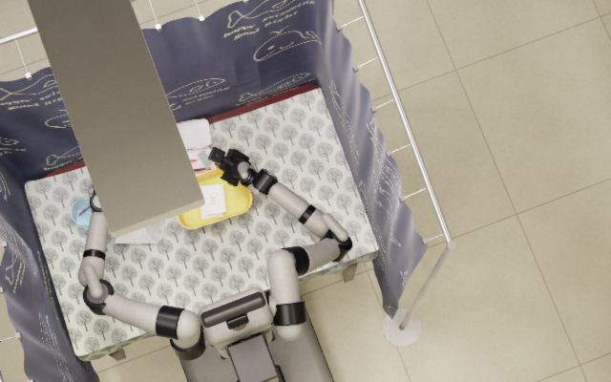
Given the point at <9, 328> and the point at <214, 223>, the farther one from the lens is the point at <9, 328>.
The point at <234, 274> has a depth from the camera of 445 cm.
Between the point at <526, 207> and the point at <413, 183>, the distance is 43 cm.
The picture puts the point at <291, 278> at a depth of 396 cm.
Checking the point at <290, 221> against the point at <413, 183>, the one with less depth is the point at <290, 221>.
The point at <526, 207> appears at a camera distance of 526 cm.
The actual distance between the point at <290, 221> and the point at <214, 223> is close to 24 cm.
